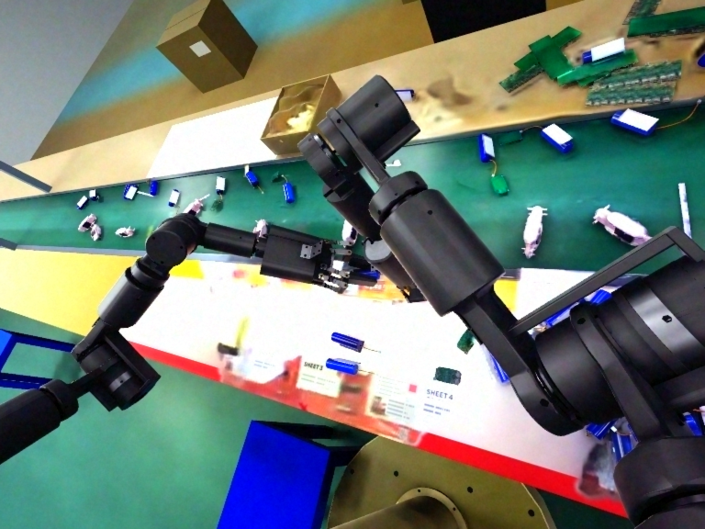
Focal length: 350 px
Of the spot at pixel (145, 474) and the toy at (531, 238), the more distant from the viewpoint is the spot at pixel (145, 474).
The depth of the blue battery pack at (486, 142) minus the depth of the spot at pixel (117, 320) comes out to 128 mm.
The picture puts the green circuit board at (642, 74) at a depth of 640 mm.
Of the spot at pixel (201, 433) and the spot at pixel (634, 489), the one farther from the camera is the spot at pixel (201, 433).
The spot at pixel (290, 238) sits 643 mm from the camera.
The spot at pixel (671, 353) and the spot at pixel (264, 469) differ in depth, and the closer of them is the spot at pixel (671, 353).
